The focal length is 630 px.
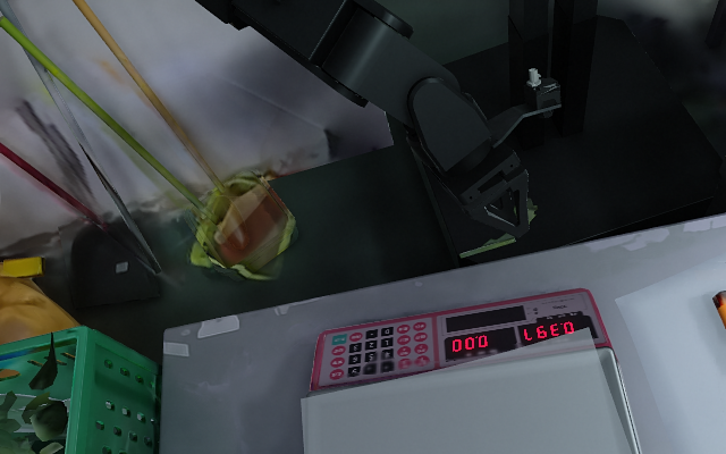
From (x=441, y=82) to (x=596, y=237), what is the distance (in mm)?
937

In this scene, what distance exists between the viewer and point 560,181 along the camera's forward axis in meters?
1.411

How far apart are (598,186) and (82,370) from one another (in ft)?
3.693

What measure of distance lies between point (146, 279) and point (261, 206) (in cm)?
39.3

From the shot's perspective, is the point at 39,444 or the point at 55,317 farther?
the point at 55,317

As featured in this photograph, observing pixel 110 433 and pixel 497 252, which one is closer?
pixel 110 433

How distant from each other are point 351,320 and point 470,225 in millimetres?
725

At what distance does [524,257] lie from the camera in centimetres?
73.0

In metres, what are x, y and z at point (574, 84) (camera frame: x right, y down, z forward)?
(0.444, -0.299, 1.312)

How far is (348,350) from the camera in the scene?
0.657m

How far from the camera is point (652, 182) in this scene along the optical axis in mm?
1360

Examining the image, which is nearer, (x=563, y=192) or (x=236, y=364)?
(x=236, y=364)

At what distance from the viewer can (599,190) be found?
137.9 centimetres

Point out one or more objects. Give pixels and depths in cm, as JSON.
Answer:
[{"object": "leaf scrap", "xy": [499, 242], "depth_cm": 63.4}]

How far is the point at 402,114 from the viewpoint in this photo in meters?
0.532

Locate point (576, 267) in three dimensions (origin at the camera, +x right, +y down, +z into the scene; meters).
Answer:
(0.243, 0.046, 0.710)

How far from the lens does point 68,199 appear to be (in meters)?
1.698

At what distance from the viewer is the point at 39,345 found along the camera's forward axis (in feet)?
2.164
